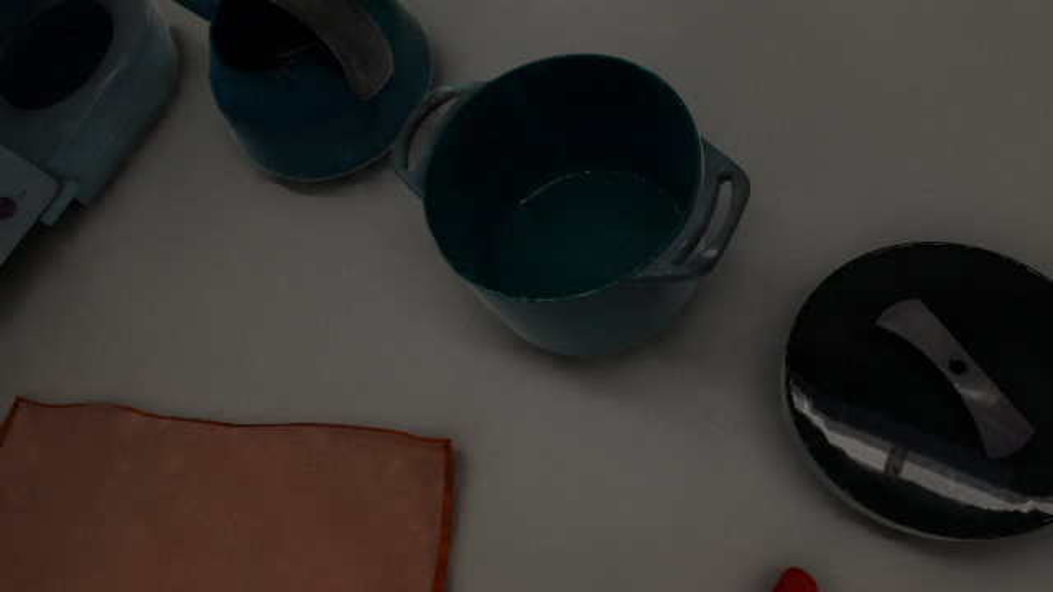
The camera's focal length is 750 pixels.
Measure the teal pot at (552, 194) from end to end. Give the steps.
Real size ≈ 13.2 cm
Opposite edges: (472, 82), (682, 307)
Size in pixels = √((682 - 472)² + (307 - 82)²) = 308 px
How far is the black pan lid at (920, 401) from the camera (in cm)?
28.8
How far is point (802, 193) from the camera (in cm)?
35.2
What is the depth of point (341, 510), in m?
0.349
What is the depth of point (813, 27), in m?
0.384
